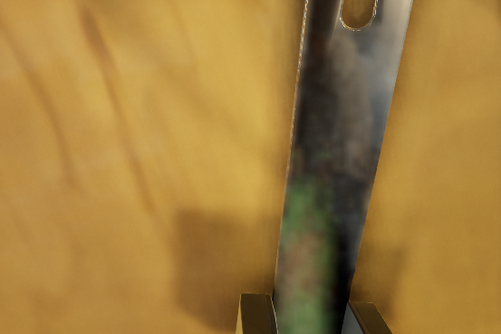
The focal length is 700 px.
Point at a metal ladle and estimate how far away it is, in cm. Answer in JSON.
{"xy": [313, 315], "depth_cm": 16.7}
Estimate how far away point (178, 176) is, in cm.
16.6
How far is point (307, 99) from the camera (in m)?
0.147
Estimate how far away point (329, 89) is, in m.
0.146
